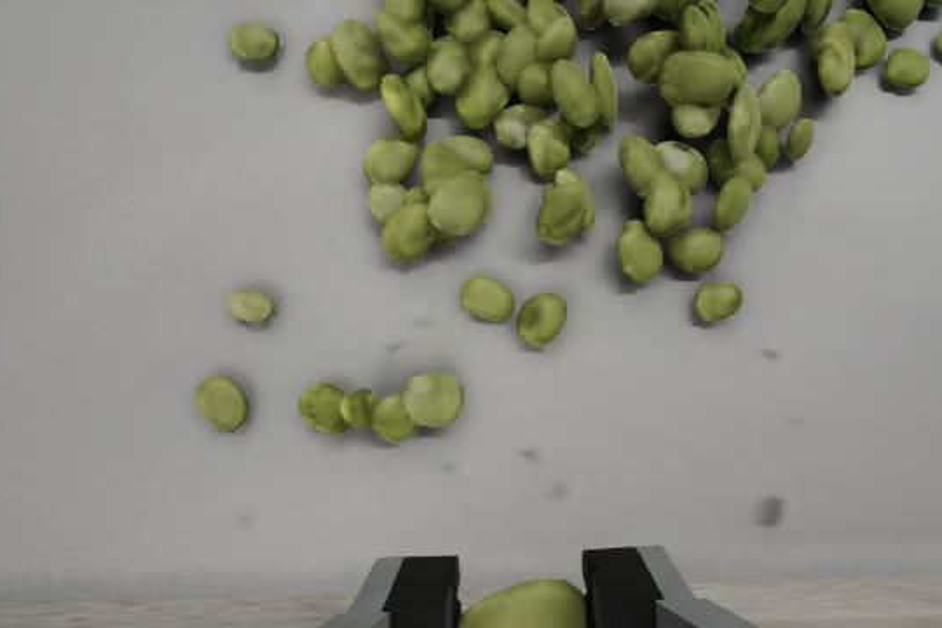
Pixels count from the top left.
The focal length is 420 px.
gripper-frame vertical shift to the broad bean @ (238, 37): Up by 16.0 centimetres
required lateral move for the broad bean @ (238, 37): Left
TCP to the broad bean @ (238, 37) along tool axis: 8.5 centimetres
